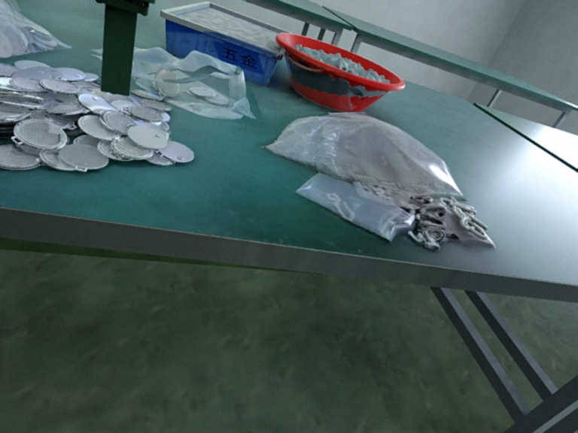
Operator: how far away is the plastic bag at pixel (387, 152) from the camera in this shot
Use a full sentence.
Robot: Seen from the camera, the plastic bag at pixel (387, 152) lies at a depth of 548 mm.
Operator: how far away is the red bucket at pixel (317, 44) from the camera in this shot
Use a full sentence.
Robot: Seen from the camera, the red bucket at pixel (317, 44) lies at a depth of 908 mm.
Operator: how far away is the metal disc at pixel (160, 141) from the camera in this shot
Use a full sentence.
Robot: Seen from the camera, the metal disc at pixel (160, 141) lies at a depth of 414 mm.
Operator: how far away is the flat bag at pixel (390, 225) from the camera in this shot
Use a full sentence.
Robot: Seen from the camera, the flat bag at pixel (390, 225) lies at a depth of 429 mm.
Operator: how far away is the container at pixel (252, 31) from the camera in this shot
Use a full sentence.
Robot: Seen from the camera, the container at pixel (252, 31) lies at a depth of 870 mm.
Operator: how far away is the point at (552, 145) from the camera in this shot
Use a full sentence.
Robot: Seen from the camera, the point at (552, 145) lies at a depth of 1306 mm.
Operator: Give me the range from the camera to the point at (193, 31). Use a full sentence.
Robot: In camera coordinates, the point at (193, 31) has a depth of 707 mm.
